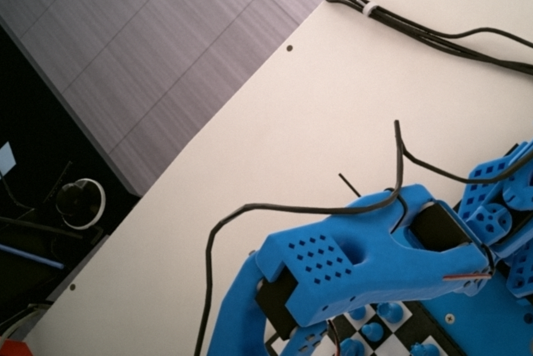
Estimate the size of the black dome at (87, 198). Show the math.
Actual size ≈ 5.1 cm
Opposite edges: (61, 215), (103, 190)
Apparent size = √((103 − 61)² + (215 − 190)²) = 49 px
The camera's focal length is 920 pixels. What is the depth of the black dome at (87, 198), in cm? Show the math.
Depth = focal length × actual size ÷ apparent size = 920 × 5.1 ÷ 49 = 95.8 cm
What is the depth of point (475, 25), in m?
0.804
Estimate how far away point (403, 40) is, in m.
0.828
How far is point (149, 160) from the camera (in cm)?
180.2
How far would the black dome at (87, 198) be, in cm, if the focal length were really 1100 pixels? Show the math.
Depth = focal length × actual size ÷ apparent size = 1100 × 5.1 ÷ 49 = 114.5 cm
